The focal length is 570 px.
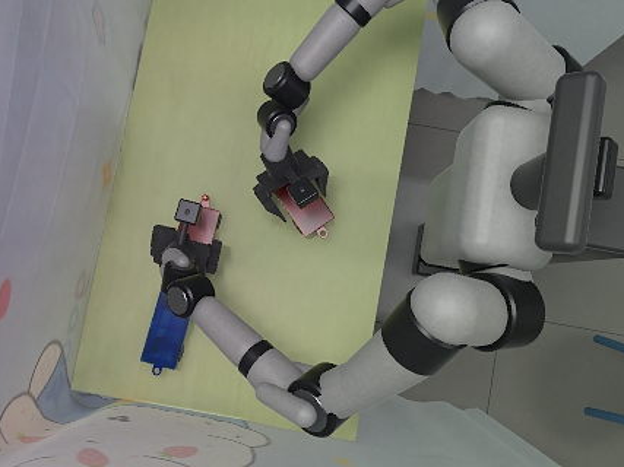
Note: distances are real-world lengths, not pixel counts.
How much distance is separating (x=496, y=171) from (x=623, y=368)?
1.59 metres

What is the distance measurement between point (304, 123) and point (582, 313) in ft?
4.21

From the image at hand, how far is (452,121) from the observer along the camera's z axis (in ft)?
6.54

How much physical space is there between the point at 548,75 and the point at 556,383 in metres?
1.51

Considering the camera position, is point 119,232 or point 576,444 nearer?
point 119,232

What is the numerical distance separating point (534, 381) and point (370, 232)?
42.10 inches

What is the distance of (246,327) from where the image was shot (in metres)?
0.88

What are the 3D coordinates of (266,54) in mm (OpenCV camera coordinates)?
(-100, -392, 1240)

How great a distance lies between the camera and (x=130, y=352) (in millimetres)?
1179

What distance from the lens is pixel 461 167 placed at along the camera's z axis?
74.2 centimetres

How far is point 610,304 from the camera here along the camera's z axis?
1949 millimetres

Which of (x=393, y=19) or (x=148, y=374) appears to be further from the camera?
(x=393, y=19)

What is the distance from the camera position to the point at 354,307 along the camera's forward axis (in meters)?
1.20

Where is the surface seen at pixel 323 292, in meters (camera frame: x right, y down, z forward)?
(0.024, 0.125, 1.197)

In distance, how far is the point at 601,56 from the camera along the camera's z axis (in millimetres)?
2025

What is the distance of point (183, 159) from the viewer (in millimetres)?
1216

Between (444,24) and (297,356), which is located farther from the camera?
(297,356)

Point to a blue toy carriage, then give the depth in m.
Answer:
[164,337], 1.140 m
